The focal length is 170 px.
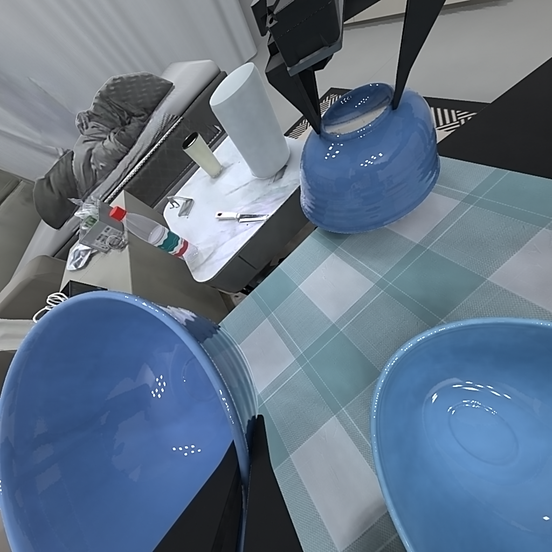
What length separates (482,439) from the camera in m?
0.15

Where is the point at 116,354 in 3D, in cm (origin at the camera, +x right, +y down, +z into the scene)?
(-13.8, 6.8, 15.1)

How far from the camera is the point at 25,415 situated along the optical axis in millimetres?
116

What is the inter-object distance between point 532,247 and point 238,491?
0.33m

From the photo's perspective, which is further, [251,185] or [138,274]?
[251,185]

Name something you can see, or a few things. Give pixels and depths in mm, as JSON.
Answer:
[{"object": "blue bowl", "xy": [339, 173], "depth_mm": 179}, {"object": "water bottle", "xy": [166, 242], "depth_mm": 504}, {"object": "light grey canister", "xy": [247, 102], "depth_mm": 406}, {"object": "cream tumbler", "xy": [193, 150], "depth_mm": 636}]

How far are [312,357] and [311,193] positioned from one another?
21.5cm

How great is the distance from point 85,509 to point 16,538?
2.7cm

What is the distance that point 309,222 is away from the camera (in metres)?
0.87

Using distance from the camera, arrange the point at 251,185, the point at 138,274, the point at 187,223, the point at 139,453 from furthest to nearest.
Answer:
the point at 187,223
the point at 251,185
the point at 138,274
the point at 139,453

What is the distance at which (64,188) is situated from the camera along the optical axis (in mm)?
1090

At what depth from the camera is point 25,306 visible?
0.89 m

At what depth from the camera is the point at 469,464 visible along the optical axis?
147 millimetres

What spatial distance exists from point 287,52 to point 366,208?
0.501 ft

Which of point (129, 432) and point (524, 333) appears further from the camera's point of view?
point (129, 432)

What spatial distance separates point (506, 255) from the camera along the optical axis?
189mm

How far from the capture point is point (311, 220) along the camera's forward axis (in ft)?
0.84

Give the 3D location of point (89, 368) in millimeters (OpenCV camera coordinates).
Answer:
(-150, 75, 140)
